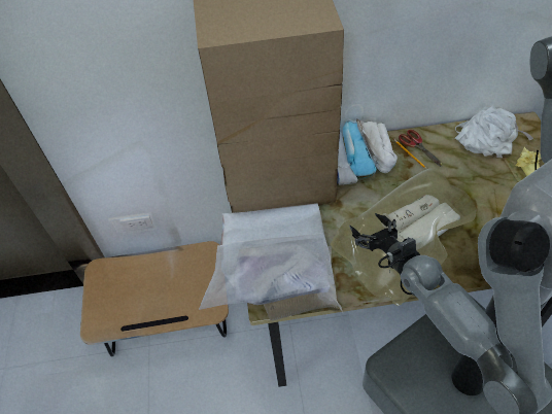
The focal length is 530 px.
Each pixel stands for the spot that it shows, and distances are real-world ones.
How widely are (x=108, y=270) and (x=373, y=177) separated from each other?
1.22 meters

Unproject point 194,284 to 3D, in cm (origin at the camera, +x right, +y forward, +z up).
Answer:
(-34.7, 225.2, -33.0)

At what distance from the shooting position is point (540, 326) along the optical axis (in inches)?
42.09

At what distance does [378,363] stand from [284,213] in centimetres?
70.8

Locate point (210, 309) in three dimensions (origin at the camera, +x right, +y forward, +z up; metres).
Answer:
(-0.268, 2.172, -0.421)

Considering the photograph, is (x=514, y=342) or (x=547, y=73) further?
(x=547, y=73)

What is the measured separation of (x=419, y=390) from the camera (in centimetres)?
192.2

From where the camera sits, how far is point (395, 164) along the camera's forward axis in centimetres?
195.5

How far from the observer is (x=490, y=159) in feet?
6.37

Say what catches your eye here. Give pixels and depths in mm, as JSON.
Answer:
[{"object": "brown cardboard box", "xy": [280, 14], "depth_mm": 1395}, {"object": "low folding desk", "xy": [134, 295], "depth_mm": 2240}, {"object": "rolled blue shirt", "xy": [352, 141], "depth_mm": 1949}]

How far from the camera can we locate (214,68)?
137.4cm

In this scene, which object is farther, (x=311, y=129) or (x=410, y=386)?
(x=410, y=386)

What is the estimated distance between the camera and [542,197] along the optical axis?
105.5cm

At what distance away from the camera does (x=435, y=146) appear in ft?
6.56

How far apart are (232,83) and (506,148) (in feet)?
3.60

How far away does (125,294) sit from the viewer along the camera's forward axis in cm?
224.6

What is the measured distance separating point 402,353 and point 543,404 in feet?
3.08

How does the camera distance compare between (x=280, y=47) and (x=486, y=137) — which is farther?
(x=486, y=137)
